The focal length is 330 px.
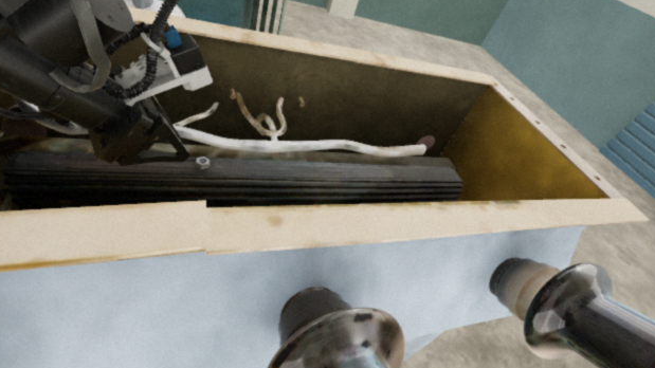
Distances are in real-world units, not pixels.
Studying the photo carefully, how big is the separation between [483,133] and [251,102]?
0.489 m

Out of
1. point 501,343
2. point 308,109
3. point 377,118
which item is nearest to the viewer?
point 308,109

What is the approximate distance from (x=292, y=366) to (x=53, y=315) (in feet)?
0.683

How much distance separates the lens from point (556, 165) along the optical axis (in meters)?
0.562

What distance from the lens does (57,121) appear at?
0.325 m

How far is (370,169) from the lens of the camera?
1.872 ft

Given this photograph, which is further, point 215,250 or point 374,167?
point 374,167

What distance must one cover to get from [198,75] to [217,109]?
230 millimetres

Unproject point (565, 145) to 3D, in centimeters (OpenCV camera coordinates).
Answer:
(42.1, -6.8, 57.7)

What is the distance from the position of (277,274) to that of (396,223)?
13.5 centimetres

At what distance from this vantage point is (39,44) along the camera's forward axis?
24.5cm

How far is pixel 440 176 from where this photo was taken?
0.618 m

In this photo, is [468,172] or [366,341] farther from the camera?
[468,172]

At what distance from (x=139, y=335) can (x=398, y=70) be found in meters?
0.560

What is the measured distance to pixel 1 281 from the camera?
0.849 feet

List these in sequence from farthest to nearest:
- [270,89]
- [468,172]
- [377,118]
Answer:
[468,172] > [377,118] > [270,89]

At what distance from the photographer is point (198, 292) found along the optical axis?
32.0 centimetres

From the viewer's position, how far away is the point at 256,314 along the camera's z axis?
351 mm

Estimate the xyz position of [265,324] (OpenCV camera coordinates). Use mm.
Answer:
(-68, 153, 358)

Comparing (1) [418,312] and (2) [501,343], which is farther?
(2) [501,343]

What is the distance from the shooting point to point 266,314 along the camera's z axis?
35.5 cm

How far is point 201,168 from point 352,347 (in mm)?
315

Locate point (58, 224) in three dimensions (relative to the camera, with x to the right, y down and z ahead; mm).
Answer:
(-181, 27, 222)
